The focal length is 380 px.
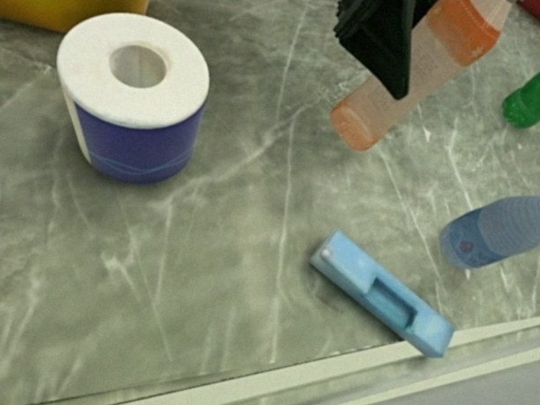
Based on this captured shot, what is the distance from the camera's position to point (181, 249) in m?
0.376

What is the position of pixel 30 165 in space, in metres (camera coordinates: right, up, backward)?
(-0.211, 0.032, -0.370)

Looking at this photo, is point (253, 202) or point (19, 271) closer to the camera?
point (19, 271)

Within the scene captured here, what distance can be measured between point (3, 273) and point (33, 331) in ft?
0.177

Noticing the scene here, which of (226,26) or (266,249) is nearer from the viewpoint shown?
(266,249)

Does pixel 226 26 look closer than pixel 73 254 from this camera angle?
No

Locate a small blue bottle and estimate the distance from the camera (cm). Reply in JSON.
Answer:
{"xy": [525, 215], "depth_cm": 34.9}

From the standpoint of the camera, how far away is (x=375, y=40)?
0.332m

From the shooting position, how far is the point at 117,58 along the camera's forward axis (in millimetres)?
314

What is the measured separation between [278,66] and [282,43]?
0.129ft

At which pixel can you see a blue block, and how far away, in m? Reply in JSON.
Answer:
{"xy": [405, 313], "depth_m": 0.386}

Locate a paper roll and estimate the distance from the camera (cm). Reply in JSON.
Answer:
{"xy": [144, 105], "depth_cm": 29.4}

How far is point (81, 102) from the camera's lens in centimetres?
28.3

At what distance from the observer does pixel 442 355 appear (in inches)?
14.54

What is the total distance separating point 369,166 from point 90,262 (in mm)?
322

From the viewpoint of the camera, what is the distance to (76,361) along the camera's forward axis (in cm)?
32.1

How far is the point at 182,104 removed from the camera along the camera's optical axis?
303mm

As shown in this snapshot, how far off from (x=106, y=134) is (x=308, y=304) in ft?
0.784

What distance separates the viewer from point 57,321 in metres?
0.329

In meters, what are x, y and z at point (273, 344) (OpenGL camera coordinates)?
(0.005, -0.137, -0.364)
